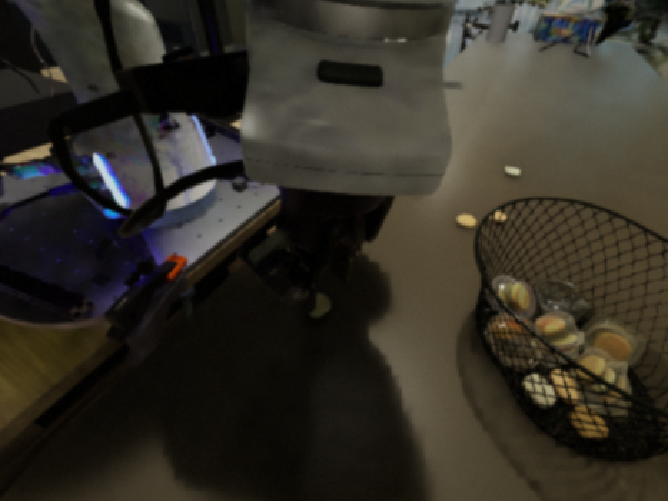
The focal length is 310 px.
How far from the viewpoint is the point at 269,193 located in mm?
515

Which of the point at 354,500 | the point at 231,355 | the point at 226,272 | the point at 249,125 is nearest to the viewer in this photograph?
the point at 249,125

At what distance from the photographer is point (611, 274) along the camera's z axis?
34.2 centimetres

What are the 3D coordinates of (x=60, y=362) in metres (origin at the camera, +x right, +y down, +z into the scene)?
(-0.272, 0.110, 0.327)

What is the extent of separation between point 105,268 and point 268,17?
1.338 ft

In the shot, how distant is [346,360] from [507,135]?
0.578 m

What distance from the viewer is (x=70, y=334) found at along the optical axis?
34.9 centimetres

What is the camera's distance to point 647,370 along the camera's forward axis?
0.873ft

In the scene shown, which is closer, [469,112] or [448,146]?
[448,146]

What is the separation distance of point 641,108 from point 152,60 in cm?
105.7

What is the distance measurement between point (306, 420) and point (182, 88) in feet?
0.775

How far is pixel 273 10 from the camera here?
102 mm

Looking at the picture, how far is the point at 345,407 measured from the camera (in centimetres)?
24.9

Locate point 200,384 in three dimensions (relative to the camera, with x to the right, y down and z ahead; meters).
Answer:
(-0.107, 0.108, 0.263)

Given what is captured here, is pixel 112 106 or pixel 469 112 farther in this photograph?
pixel 469 112

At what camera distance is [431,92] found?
0.096 metres

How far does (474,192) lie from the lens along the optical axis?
45.6 centimetres
